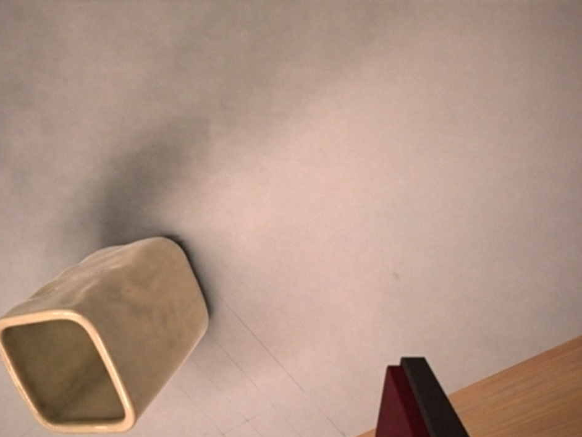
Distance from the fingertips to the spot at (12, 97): 0.312 m.
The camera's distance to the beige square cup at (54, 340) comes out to 0.339 m.
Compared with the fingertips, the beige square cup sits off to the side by 0.107 m to the left.
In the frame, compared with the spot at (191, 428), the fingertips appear higher.
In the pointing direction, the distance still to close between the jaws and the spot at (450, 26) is 0.176 m.
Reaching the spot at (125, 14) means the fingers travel 0.056 m to the left, 0.048 m up and 0.244 m forward.
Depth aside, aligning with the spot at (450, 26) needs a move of 0.115 m to the right and 0.049 m up.
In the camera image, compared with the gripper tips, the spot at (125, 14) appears higher.
